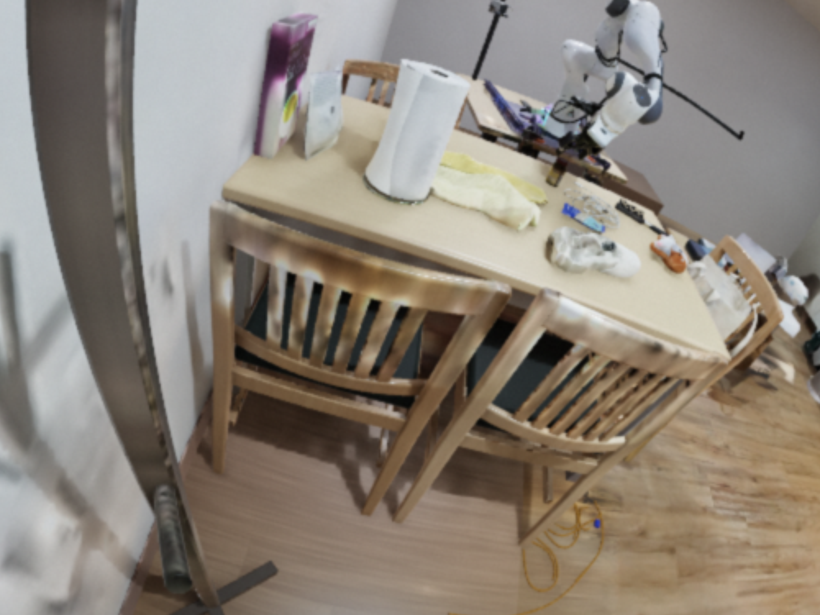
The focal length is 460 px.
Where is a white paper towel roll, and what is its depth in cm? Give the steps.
Position in the image: (405, 163)
Edge pixels: (385, 124), (446, 145)
Span in pixels = √((446 - 385)² + (145 - 124)²) = 65 px
Real span ≈ 13.4 cm
Depth = focal length × real span / span in pixels = 460 × 13.4 / 65 = 94.8 cm
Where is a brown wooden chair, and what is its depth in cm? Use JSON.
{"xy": [355, 323], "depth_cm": 75.9}
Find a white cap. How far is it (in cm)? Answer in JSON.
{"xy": [607, 255], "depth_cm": 100.5}
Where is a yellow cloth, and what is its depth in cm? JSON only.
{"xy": [505, 195], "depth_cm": 107.2}
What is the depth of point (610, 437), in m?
0.90
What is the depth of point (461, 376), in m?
1.14
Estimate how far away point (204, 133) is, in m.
0.71
